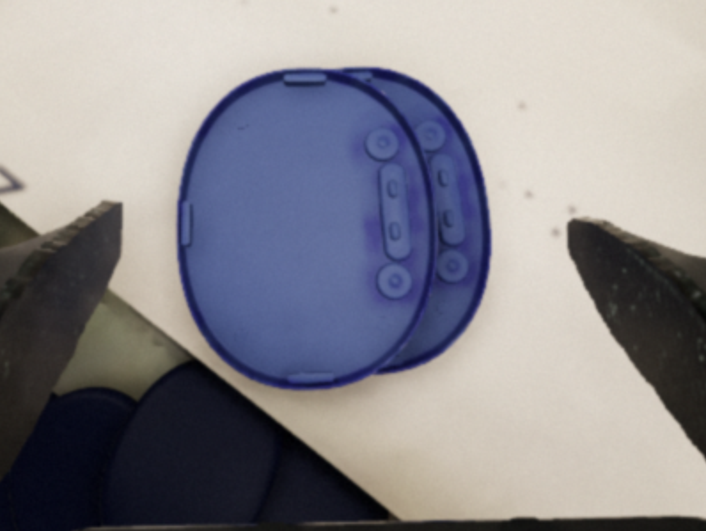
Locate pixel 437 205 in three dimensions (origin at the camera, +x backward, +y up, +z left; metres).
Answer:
(-0.153, 0.017, -0.022)

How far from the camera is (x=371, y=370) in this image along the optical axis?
14.1 centimetres

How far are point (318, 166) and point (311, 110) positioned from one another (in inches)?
0.60

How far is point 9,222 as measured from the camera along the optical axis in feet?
0.723

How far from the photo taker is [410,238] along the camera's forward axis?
0.146m

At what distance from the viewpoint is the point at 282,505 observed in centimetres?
23.6

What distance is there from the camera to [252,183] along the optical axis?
146 mm

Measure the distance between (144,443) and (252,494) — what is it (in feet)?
0.156

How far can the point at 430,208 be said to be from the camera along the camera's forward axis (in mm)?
147

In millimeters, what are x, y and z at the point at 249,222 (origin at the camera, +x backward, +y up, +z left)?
(-145, 12, 27)

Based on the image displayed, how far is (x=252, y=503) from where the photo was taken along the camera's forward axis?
0.754 ft

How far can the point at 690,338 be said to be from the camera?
0.086m

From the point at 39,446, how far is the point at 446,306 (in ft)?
0.603

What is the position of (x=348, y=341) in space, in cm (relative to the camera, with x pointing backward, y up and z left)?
(-14.4, -1.8, 0.1)

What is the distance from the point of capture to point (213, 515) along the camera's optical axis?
0.226 m
